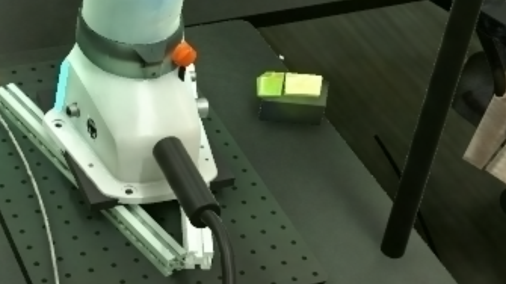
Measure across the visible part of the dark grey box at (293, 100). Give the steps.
Real size ≈ 6.8 cm
Endpoints: (272, 98), (326, 104)
Size in pixels = √((326 − 272)² + (104 − 98)²) = 54 px
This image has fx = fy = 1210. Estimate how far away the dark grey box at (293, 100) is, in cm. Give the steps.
Depth = focal length × real size ÷ size in pixels = 1210 × 6.8 ÷ 54 = 152.4 cm
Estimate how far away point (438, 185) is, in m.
2.667
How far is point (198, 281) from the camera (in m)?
1.271
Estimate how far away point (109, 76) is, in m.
1.322
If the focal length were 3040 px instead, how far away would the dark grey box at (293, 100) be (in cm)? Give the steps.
Depth = focal length × real size ÷ size in pixels = 3040 × 6.8 ÷ 54 = 382.8 cm
